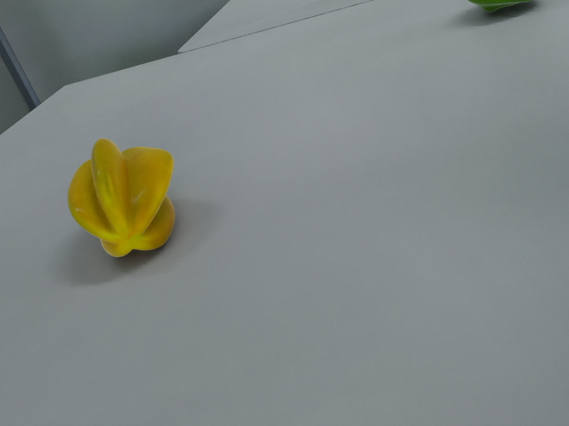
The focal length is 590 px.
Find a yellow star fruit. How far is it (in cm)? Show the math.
Position in the image: (113, 183)
Edges: (68, 189), (174, 209)
Size in the image = √((174 − 68)² + (209 − 189)²) = 108 px
Actual size ≈ 7.3 cm
Depth = focal length × actual size / size in the image = 590 × 7.3 / 108 = 39.9 cm
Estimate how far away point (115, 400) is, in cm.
28.8
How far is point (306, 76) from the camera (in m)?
0.648
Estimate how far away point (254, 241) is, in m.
0.379
